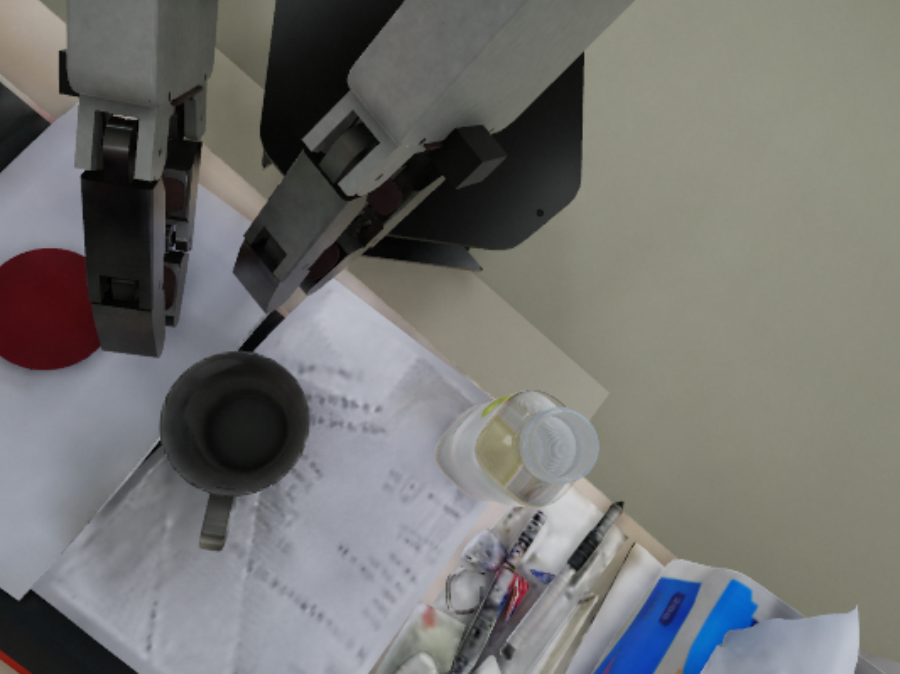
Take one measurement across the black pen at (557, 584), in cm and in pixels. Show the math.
Actual size ≈ 15.0 cm
Endpoints: (503, 657), (622, 500)
Size in pixels = √((622 − 503)² + (657 − 500)²) = 197 px
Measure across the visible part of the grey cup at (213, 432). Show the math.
Actual size ≈ 8.1 cm
Endpoints: (167, 393), (273, 484)
Size in pixels = √((273 − 167)² + (484 − 393)²) = 140 px
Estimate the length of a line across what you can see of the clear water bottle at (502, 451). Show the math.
Actual size ≈ 6.7 cm
Endpoints: (496, 398), (508, 504)
Size in pixels = √((508 − 496)² + (504 − 398)²) = 107 px
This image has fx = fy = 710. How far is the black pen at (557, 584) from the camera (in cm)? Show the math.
Distance = focal length × actual size / size in pixels = 710 × 15.0 / 197 = 54.1 cm
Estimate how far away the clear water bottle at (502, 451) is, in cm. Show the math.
Distance = focal length × actual size / size in pixels = 710 × 6.7 / 107 = 44.5 cm
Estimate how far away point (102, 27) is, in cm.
31.9
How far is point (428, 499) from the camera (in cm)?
53.4
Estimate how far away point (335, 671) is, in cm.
49.6
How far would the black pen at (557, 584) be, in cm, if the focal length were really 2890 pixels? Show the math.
Distance = focal length × actual size / size in pixels = 2890 × 15.0 / 197 = 220.1 cm
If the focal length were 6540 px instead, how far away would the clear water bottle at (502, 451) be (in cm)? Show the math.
Distance = focal length × actual size / size in pixels = 6540 × 6.7 / 107 = 409.5 cm
